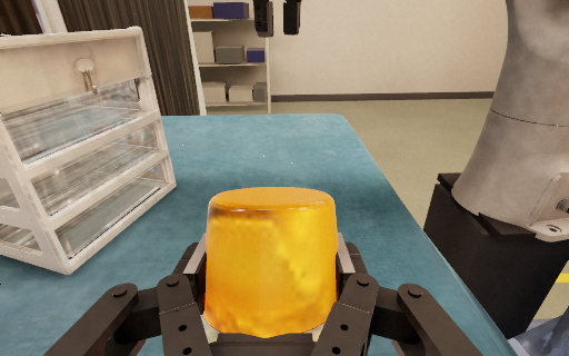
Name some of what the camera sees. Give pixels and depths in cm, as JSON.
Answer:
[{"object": "white drawer organizer", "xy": [77, 85], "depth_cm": 33.5}]

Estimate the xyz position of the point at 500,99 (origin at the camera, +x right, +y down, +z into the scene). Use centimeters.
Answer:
(28.2, -10.2, 39.1)

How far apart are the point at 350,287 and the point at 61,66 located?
364 millimetres

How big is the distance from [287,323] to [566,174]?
0.43 metres

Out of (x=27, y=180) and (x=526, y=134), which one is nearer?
(x=27, y=180)

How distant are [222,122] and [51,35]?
0.54 m

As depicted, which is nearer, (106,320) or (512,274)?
(106,320)

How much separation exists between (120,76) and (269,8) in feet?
0.70

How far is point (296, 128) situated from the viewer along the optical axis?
785 mm

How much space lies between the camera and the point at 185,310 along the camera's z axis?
9.9 centimetres

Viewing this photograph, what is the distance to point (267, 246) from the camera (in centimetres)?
12.1

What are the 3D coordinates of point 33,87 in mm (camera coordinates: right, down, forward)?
(-244, -88, 291)

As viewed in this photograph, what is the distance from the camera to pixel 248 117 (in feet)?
2.87

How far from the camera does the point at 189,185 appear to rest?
527 mm

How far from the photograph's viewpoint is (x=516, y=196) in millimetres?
395

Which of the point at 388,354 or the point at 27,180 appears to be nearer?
the point at 388,354

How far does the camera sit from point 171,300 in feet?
0.36

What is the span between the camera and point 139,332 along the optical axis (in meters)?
0.12
